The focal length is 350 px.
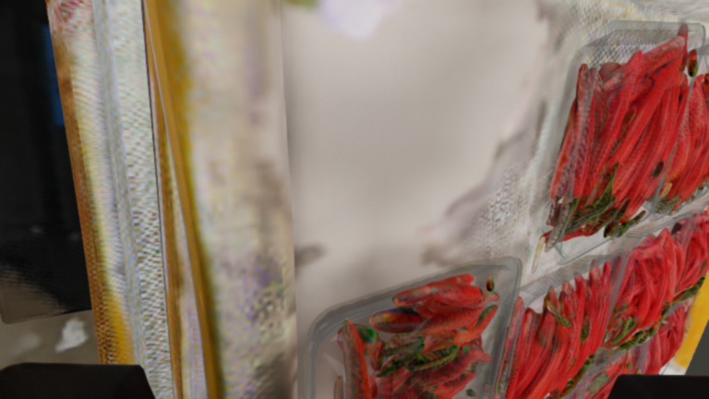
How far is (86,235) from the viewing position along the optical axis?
8.97 inches

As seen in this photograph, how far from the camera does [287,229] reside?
0.308 feet

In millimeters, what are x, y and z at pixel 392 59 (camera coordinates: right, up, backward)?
(13, 49, -122)

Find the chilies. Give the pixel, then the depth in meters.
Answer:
[653,109], 0.183 meters

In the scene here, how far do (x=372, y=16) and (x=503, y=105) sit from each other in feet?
0.26

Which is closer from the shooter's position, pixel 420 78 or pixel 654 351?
pixel 420 78

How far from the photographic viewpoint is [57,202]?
1.041ft

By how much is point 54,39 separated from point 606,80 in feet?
0.98

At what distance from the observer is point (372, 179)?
0.13m

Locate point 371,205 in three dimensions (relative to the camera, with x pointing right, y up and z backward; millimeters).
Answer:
(7, -2, -137)

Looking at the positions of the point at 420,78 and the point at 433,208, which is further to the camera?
the point at 433,208

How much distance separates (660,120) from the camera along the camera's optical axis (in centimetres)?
19.7

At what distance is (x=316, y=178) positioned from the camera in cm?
12.0

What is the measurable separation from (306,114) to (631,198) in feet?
0.70

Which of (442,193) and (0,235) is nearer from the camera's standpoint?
(442,193)

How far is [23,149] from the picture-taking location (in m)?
0.30

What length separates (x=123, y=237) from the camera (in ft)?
0.64

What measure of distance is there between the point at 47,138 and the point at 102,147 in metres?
0.14
